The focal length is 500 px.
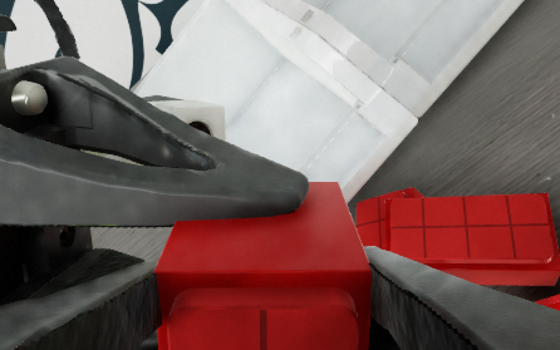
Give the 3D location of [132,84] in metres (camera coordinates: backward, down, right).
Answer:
(-0.633, -0.116, -0.188)

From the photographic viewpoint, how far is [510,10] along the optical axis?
0.770 feet

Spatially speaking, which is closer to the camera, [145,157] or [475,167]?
[145,157]

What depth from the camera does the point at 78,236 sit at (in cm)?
14.9

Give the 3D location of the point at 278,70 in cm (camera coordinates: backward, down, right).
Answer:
(-39.0, -8.2, -0.2)

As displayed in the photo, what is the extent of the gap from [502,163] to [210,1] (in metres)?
0.221

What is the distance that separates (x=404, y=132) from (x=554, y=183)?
0.225 ft

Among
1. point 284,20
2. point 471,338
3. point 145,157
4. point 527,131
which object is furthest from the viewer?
point 284,20

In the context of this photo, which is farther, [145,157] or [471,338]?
[145,157]

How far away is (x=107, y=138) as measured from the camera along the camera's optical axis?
119 millimetres

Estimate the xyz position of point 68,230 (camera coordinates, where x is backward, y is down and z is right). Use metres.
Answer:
(-0.148, 0.016, -0.062)

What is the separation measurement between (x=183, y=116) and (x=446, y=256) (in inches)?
4.46

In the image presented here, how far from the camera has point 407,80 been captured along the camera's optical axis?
24.0 centimetres

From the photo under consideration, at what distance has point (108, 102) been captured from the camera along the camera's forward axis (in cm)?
11.5

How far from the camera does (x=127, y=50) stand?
0.600 meters

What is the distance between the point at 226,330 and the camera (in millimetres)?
70

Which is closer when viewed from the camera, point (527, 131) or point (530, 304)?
point (530, 304)

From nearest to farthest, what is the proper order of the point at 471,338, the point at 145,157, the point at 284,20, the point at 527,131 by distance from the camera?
the point at 471,338 < the point at 145,157 < the point at 527,131 < the point at 284,20

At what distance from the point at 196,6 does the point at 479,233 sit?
18.74 inches

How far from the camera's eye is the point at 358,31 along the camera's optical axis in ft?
1.128

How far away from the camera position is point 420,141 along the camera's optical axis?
0.274m

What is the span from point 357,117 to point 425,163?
4.8 cm
